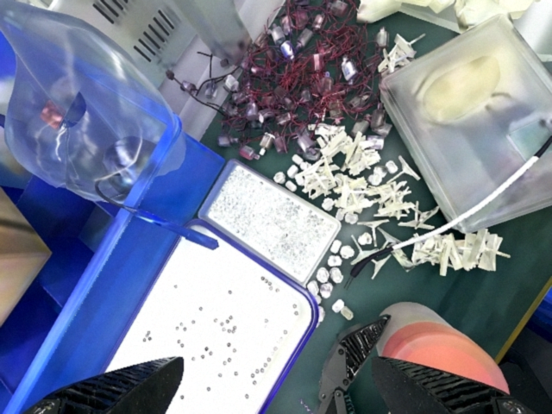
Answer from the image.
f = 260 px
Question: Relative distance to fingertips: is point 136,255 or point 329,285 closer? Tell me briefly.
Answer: closer: point 329,285

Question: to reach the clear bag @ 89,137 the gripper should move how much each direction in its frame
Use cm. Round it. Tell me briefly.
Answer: It needs 17 cm to the left, 15 cm up and 6 cm forward.

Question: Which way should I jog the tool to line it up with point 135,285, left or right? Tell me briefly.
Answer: Left.

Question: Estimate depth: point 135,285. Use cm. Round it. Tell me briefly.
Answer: It's roughly 33 cm from the lens.

